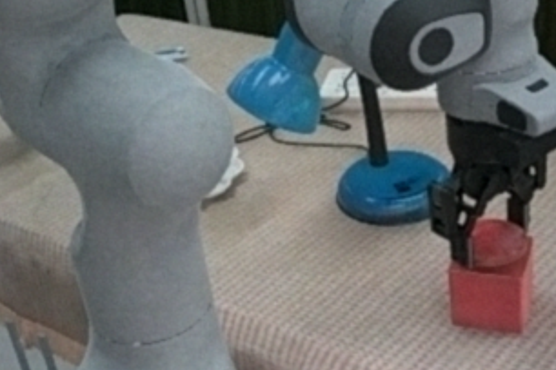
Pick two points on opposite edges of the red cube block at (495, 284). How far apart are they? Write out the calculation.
Physical size: about 8.2 cm
Edges: (449, 284), (532, 284)
Apparent size = 532 - 449 = 83 px
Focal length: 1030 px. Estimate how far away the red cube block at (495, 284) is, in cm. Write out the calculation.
Distance from the camera = focal length * physical size / apparent size = 1030 * 8.2 / 83 = 101.8 cm
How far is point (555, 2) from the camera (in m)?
1.575
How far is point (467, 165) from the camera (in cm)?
93.9
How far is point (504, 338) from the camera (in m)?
1.018
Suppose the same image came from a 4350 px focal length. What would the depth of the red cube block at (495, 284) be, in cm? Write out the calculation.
Distance from the camera = focal length * physical size / apparent size = 4350 * 8.2 / 83 = 429.8 cm
